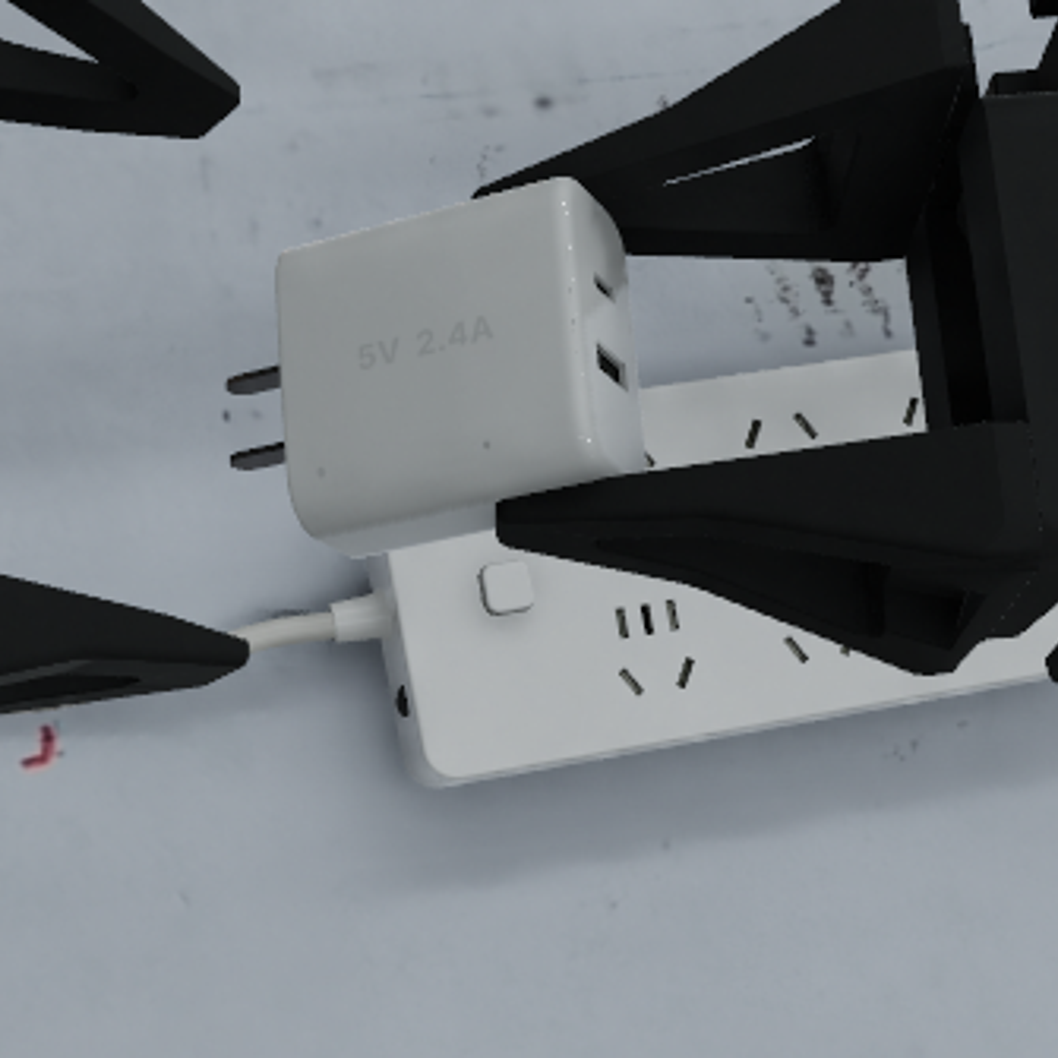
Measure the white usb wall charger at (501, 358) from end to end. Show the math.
Physical size ≈ 5.5 cm
Endpoints: (284, 417), (630, 324)
Size in the image = √((630 - 284)² + (417 - 324)²) = 358 px
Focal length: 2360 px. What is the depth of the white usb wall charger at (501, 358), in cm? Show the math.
Depth = focal length × physical size / size in the image = 2360 × 5.5 / 358 = 36.3 cm
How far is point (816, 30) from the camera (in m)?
0.351
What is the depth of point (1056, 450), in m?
0.328
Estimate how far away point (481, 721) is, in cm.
55.9
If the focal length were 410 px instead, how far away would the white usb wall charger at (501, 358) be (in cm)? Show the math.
Depth = focal length × physical size / size in the image = 410 × 5.5 / 358 = 6.3 cm
